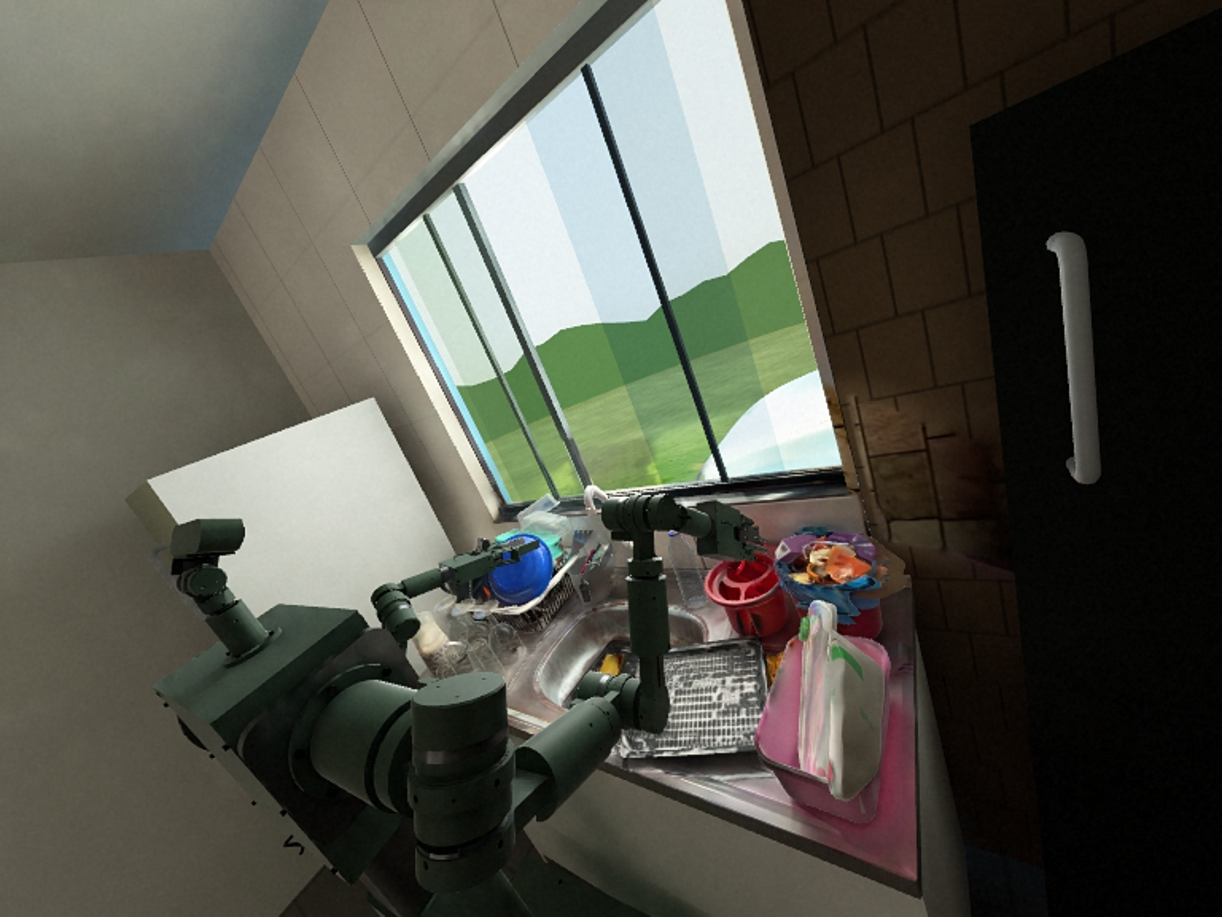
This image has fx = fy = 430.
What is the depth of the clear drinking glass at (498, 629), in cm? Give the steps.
True size ≈ 17.6 cm
Edge pixels: (484, 603), (515, 661)
Apparent size = sqrt((515 - 484)^2 + (661 - 603)^2) = 66 px
Depth = focal length * true size / apparent size = 430 * 17.6 / 66 = 114.7 cm
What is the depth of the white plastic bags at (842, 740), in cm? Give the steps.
True size ≈ 19.6 cm
Edge pixels: (840, 799), (847, 640)
Apparent size = sqrt((847 - 840)^2 + (799 - 640)^2) = 159 px
Depth = focal length * true size / apparent size = 430 * 19.6 / 159 = 53.0 cm
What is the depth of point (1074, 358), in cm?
37.4
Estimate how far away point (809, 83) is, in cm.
64.9
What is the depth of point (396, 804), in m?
0.406
